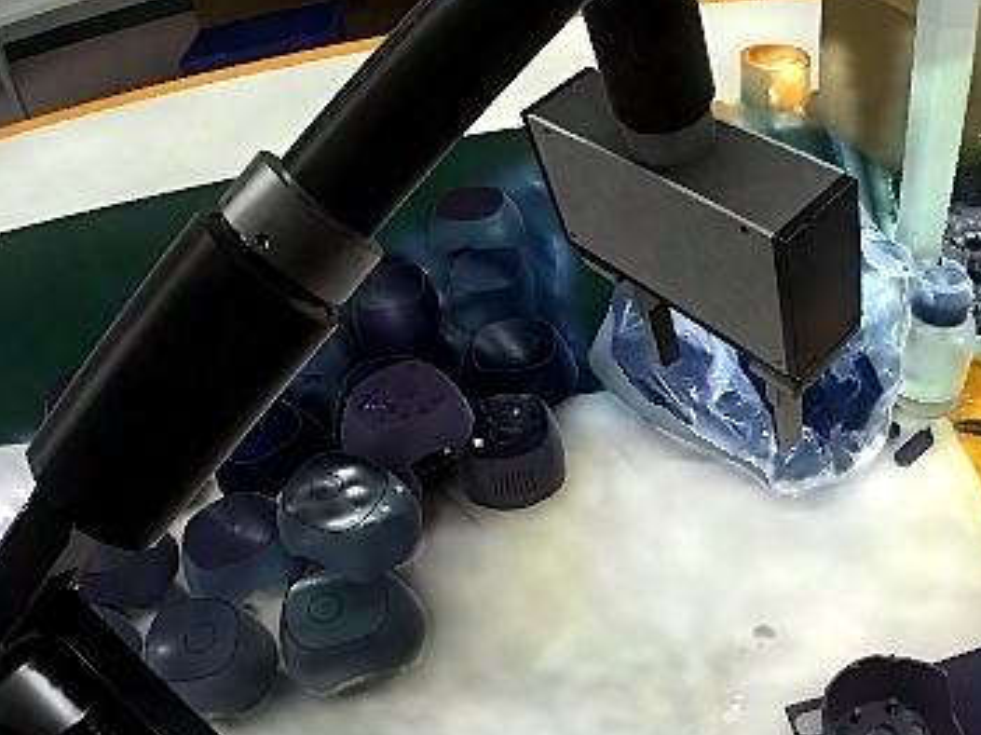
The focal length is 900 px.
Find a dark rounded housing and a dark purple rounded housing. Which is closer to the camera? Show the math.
Dark rounded housing: at (873, 700), depth ≈ 51.3 cm
Dark purple rounded housing: at (395, 398), depth ≈ 67.0 cm
Comparison: 51.3 < 67.0
Closer: dark rounded housing
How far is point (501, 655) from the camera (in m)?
0.59
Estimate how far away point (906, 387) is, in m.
0.70
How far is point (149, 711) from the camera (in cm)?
26.2
